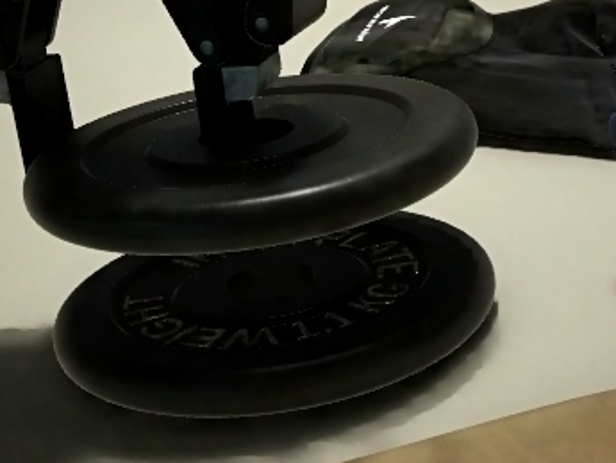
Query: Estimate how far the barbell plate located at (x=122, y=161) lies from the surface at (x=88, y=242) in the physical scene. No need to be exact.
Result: 5 cm
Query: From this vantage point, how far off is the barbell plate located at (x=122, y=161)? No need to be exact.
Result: 58 cm
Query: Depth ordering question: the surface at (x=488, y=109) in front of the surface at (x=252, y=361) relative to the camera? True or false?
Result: false
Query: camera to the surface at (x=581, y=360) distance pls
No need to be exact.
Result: 55 cm
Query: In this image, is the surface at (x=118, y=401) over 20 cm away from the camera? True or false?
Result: true
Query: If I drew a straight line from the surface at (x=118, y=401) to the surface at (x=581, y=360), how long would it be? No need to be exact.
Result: 13 cm
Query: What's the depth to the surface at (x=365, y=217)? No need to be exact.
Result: 53 cm
